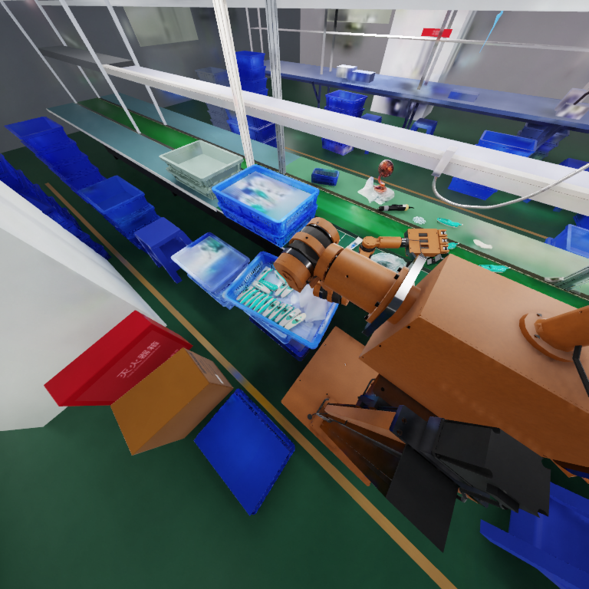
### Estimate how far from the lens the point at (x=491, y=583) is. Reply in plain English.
That's 913 mm.

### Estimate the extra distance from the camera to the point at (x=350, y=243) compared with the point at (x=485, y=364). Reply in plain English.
That's about 896 mm.

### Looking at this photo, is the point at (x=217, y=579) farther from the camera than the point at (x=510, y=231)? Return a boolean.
false

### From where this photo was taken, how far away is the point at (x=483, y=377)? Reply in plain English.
About 260 mm.

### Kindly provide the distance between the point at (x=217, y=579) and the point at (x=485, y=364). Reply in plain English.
I get 1680 mm.

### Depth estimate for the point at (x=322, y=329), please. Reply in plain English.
It's about 919 mm away.

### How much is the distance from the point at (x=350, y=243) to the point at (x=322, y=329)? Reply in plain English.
They're about 592 mm apart.

